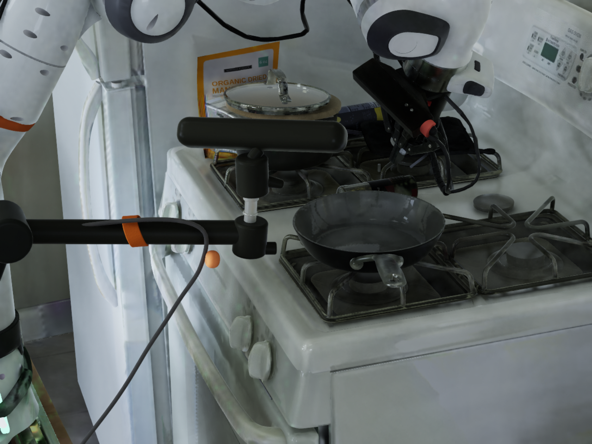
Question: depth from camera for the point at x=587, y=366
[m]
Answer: about 1.93 metres

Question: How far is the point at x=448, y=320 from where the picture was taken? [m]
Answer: about 1.84 metres

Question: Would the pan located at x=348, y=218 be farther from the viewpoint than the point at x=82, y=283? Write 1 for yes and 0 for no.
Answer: 0

